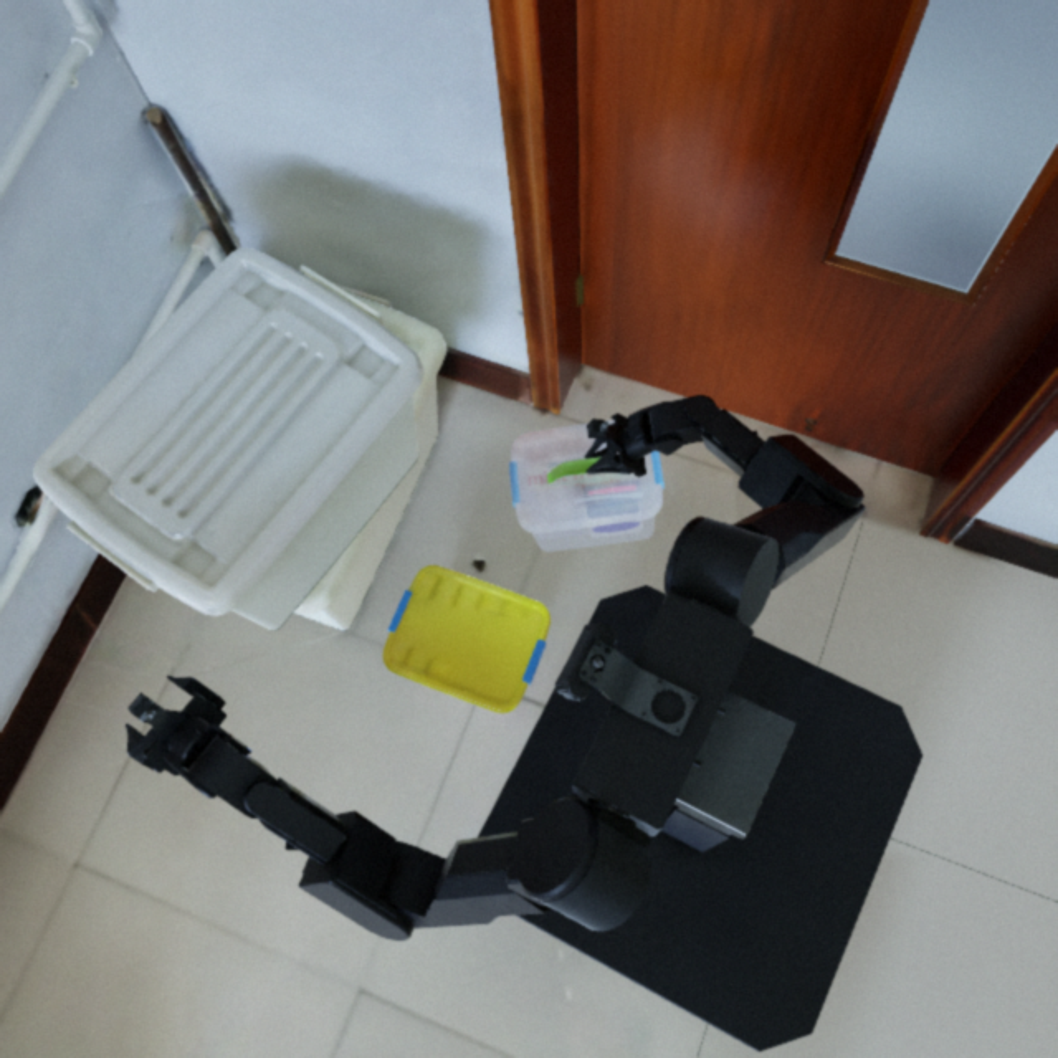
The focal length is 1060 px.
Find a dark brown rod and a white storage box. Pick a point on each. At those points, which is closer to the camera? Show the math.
Dark brown rod: at (205, 202), depth ≈ 199.2 cm
White storage box: at (286, 579), depth ≈ 166.4 cm
Depths: 166.4 < 199.2
Answer: white storage box
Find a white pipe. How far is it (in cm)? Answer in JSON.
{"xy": [48, 95], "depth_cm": 153.0}
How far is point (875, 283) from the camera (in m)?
1.704
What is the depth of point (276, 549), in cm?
150.3
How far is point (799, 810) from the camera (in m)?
1.767
